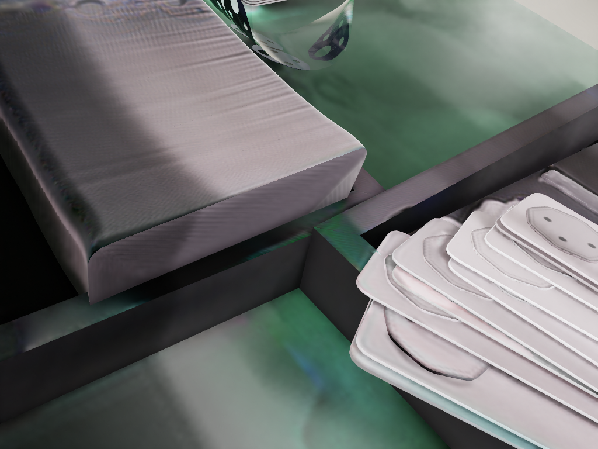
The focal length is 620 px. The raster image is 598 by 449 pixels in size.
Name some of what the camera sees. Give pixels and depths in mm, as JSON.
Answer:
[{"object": "clear film strip", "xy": [306, 51], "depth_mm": 531}, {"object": "white card", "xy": [566, 227], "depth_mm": 385}, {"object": "pale grey strip", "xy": [577, 189], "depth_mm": 431}]

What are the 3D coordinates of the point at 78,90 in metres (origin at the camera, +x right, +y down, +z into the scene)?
(-0.123, -0.075, 0.347)

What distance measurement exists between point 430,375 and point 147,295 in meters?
0.139

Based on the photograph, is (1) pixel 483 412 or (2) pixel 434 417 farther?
(2) pixel 434 417

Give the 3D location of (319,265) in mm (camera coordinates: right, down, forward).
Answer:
(11, 23, 352)

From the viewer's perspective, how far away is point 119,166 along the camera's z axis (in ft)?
1.003

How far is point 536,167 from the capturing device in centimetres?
47.1

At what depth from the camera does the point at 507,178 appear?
0.444 m

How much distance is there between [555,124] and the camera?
1.487 ft

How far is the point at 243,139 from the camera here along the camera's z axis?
0.335 meters

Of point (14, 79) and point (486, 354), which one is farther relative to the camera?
point (14, 79)

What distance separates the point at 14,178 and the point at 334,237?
0.203 meters

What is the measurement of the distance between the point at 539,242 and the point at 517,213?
0.029m

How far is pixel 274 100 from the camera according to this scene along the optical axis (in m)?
0.368

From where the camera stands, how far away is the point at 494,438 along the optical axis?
291 mm

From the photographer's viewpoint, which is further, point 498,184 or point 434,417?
point 498,184

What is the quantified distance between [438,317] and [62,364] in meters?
0.182

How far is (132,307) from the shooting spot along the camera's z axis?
295mm
